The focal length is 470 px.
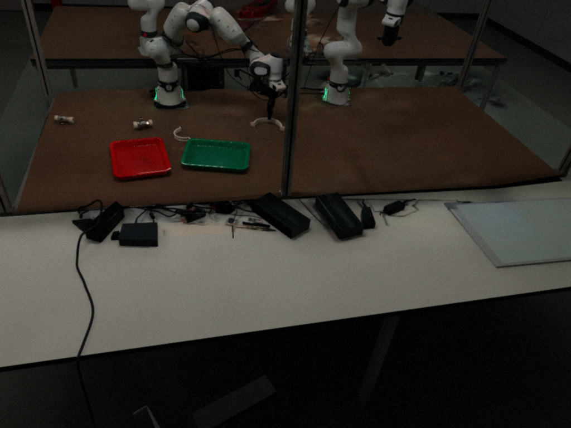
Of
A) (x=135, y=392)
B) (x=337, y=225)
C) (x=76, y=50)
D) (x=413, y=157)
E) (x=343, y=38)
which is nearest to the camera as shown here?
(x=337, y=225)

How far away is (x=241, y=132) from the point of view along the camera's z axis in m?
2.650

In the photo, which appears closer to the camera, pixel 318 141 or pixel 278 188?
pixel 278 188

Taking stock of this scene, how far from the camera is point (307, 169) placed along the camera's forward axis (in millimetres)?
2410

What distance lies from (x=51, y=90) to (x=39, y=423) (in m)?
1.842

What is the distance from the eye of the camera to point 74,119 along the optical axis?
257.0cm

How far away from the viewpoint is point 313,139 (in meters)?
2.661

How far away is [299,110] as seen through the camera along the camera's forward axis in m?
2.934

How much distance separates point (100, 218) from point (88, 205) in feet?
0.483

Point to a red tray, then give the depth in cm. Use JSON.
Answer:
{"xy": [130, 153], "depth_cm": 237.4}

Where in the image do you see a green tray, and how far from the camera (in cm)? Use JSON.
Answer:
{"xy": [216, 154], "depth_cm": 243.6}

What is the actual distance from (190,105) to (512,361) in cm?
233.9

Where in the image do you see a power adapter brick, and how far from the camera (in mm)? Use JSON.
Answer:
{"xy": [110, 222], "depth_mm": 1895}

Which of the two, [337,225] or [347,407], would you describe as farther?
[347,407]

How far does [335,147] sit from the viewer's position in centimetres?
260.4

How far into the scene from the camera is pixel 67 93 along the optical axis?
2.835 m

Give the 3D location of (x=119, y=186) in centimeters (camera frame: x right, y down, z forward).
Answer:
(-76.9, -12.5, 215.4)

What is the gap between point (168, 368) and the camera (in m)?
2.280

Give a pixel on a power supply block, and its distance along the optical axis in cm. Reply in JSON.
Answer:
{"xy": [288, 217], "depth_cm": 200.4}

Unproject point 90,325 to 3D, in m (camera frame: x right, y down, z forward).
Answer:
(-0.646, 0.369, 1.545)

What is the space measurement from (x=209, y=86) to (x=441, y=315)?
247.0 cm
